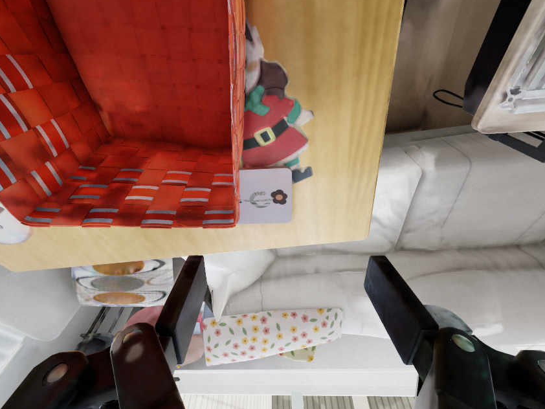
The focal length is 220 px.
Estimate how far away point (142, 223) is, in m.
0.121
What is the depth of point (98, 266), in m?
1.028
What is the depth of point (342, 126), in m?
0.170
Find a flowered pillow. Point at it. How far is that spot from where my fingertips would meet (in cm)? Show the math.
Where the fingertips would meet: pixel (283, 256), depth ≈ 12.1 cm
Flowered pillow: pixel (315, 325), depth ≈ 106.9 cm
Ahead = object depth − fingertip depth = 106.9 − 12.1 = 94.8 cm
Right of the fingertips ≈ 24.0 cm
Down from the fingertips ≈ 64.1 cm
Straight-line distance = √(ahead² + right² + down²) = √(94.8² + 24.0² + 64.1²) = 116.9 cm
